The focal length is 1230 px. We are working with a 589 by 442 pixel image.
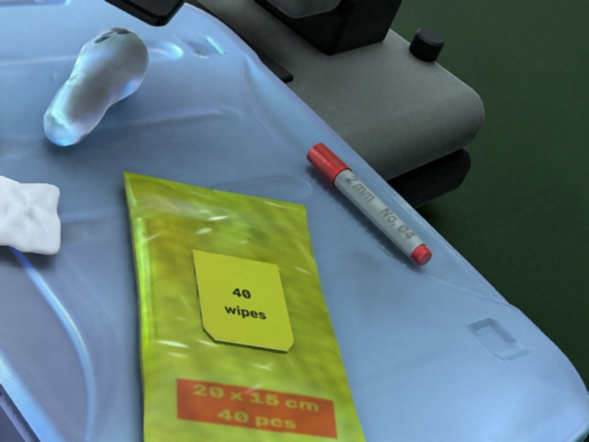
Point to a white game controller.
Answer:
(103,62)

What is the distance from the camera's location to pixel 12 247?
0.815m

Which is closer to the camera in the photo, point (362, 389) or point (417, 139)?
point (362, 389)

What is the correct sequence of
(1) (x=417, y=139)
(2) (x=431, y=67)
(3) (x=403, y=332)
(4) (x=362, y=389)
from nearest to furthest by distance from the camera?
1. (4) (x=362, y=389)
2. (3) (x=403, y=332)
3. (1) (x=417, y=139)
4. (2) (x=431, y=67)

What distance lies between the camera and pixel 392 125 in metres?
1.437

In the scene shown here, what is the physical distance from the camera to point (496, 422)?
33.41 inches

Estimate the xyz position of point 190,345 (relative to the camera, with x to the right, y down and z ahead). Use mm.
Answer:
(-65, 78, 766)

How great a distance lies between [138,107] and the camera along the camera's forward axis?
3.273ft

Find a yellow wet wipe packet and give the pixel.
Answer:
(182, 405)

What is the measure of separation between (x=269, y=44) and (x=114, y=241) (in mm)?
674

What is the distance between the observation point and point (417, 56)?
5.224ft

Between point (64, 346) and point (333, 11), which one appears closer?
point (64, 346)

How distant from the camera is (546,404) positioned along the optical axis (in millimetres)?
886

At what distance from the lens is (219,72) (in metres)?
1.089

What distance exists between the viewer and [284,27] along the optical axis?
1.530 metres

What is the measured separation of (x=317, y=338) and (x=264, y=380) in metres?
0.066

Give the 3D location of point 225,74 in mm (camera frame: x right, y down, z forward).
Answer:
(-61, -130, 1090)

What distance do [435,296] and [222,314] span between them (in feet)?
0.693

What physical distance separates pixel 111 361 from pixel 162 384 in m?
0.046
